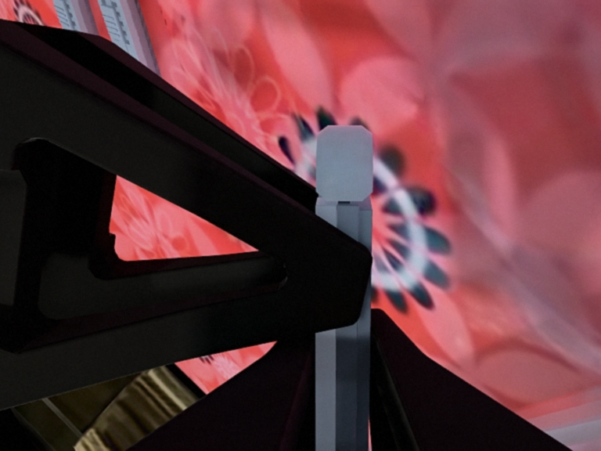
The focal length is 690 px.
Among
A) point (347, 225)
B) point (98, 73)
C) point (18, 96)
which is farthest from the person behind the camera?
point (98, 73)

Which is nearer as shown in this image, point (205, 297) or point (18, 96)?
point (18, 96)

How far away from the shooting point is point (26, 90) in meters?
0.107

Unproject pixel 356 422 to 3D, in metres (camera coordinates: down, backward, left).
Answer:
(0.039, -0.136, -0.011)

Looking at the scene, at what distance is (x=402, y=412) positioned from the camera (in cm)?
9.7

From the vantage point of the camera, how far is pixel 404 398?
99 millimetres

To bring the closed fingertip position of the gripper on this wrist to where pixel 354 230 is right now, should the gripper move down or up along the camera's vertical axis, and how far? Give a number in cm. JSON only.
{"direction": "up", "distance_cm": 2.3}

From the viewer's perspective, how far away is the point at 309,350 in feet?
0.404

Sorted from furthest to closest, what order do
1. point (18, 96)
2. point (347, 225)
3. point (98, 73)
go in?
point (98, 73) → point (347, 225) → point (18, 96)

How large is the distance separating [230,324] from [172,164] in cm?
3.1

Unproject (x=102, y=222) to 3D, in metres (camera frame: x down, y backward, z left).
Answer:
(-0.001, -0.160, 0.045)

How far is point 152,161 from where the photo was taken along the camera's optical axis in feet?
0.377

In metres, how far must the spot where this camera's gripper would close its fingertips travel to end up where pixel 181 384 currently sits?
0.730

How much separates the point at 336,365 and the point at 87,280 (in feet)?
0.205

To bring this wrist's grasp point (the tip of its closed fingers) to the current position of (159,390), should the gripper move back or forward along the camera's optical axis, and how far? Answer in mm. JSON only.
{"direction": "forward", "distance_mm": 688}

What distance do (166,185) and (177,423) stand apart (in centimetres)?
4.1

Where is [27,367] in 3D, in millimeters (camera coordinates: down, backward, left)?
(24, -118, 46)

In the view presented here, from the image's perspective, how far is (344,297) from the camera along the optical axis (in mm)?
127

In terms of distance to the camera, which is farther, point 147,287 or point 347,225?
point 147,287

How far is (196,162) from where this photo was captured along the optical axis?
4.61 inches

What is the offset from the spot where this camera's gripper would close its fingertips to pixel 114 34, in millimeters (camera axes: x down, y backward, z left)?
(-121, -201, 104)

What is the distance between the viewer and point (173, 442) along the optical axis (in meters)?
0.086

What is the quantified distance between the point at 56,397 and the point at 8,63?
96.9cm

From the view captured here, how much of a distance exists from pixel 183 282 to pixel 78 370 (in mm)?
39

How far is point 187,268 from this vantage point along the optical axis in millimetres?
156

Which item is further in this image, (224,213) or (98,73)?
(98,73)

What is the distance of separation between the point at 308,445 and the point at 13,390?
0.055 metres
